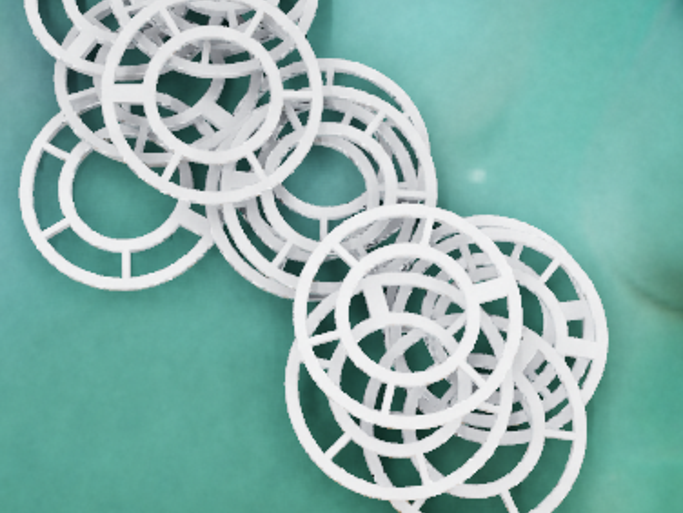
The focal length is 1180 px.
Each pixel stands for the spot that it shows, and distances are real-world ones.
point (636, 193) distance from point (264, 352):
0.10 m
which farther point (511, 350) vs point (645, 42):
point (645, 42)
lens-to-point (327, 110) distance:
0.30 m
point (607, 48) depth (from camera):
0.31 m
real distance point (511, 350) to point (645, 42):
0.10 m
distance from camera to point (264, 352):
0.29 m
